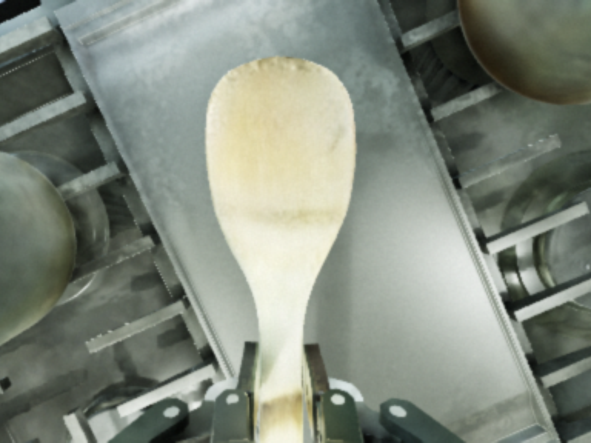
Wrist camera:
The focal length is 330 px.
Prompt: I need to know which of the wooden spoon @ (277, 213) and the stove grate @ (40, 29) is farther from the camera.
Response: The stove grate.

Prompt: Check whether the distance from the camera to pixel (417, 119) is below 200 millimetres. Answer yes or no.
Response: No

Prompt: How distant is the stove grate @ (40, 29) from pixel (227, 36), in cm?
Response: The distance is about 14.4 centimetres.

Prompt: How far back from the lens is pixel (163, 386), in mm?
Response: Around 258 millimetres.

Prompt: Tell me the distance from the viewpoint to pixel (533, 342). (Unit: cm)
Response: 33.3 centimetres.

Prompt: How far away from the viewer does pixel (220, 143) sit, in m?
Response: That's 0.131 metres.

